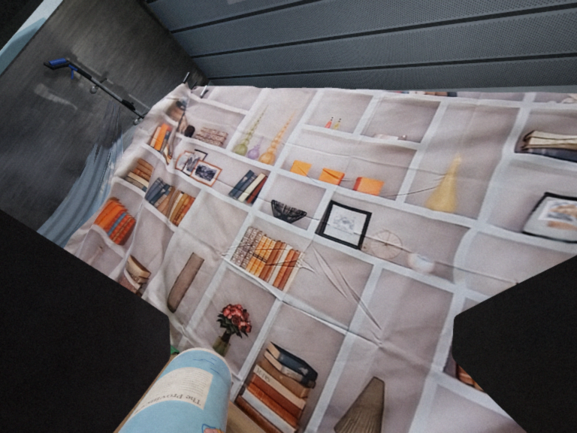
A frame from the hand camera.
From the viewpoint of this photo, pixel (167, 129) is 97.6 centimetres away.
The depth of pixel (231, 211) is 72.4 centimetres.
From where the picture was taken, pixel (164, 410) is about 26.6 centimetres away.
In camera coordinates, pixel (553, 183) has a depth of 46.1 centimetres.
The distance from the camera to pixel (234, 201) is 73.3 centimetres.
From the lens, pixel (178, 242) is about 74.0 centimetres away.
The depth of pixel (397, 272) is 50.7 centimetres.
